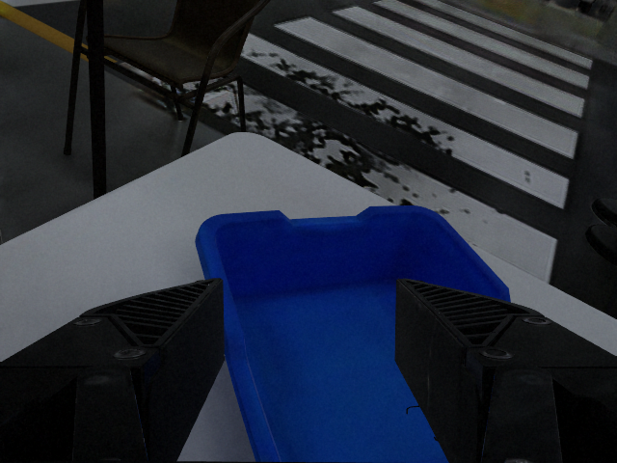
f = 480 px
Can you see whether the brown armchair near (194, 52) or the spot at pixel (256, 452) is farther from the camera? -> The brown armchair near (194, 52).
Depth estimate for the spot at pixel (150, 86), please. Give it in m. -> Approximately 1.494m.
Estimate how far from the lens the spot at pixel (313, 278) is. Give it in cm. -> Approximately 43.7cm.
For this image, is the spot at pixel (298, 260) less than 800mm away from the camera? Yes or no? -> Yes.
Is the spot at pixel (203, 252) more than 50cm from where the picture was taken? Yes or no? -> No.
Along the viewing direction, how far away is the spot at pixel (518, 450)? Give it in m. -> Approximately 0.050m.
